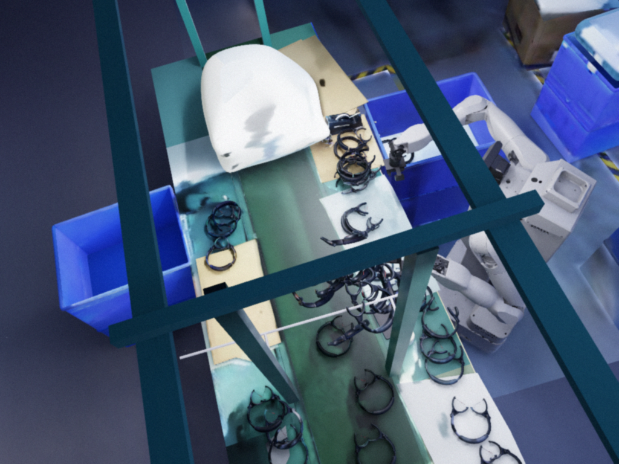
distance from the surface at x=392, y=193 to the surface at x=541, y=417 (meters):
1.50
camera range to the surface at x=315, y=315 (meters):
2.28
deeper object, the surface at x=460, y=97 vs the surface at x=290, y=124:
surface at x=460, y=97
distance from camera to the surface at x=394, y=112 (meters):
3.00
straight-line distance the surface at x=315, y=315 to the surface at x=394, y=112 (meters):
1.44
